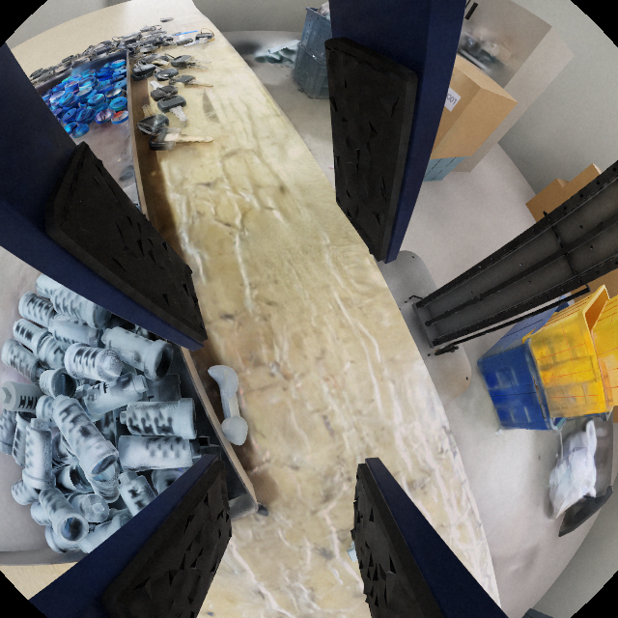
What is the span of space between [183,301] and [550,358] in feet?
4.252

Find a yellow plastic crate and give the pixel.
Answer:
(571, 329)

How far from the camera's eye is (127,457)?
82 mm

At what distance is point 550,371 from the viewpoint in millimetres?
834

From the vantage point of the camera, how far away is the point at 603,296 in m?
0.821

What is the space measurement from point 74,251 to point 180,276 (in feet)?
0.126

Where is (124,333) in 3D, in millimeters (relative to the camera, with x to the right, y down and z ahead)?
(-79, 11, 101)

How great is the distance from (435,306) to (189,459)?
2.516 ft

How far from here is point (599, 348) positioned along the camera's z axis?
2.045ft

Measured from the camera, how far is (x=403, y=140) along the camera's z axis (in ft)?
0.122

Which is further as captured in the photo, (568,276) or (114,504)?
(568,276)

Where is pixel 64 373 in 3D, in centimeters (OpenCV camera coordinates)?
(-11.4, 3.0, 9.2)

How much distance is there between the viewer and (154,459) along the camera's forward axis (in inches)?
3.42

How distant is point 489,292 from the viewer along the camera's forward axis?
1.708 feet

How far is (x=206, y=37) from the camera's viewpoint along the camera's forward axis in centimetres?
24.0

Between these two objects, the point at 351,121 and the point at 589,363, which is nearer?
the point at 351,121

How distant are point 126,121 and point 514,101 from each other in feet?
5.683

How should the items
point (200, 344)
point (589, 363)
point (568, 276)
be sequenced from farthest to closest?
point (589, 363) > point (568, 276) > point (200, 344)
